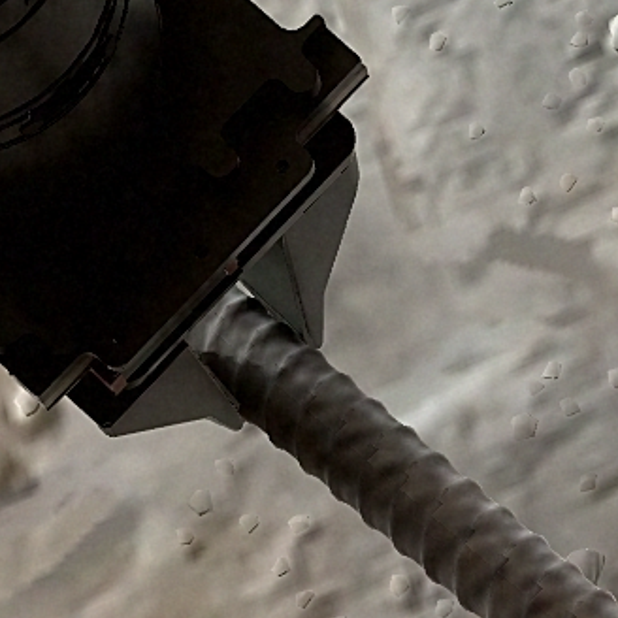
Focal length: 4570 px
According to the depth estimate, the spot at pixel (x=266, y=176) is 775 millimeters from the camera.
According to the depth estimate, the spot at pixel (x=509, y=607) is 806 millimeters from the camera.
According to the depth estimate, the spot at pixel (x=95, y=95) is 733 millimeters from the camera.
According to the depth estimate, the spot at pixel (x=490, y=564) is 810 millimeters from the camera.
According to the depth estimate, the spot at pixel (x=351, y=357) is 943 millimeters from the camera.
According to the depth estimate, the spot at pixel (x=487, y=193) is 951 millimeters from the camera.
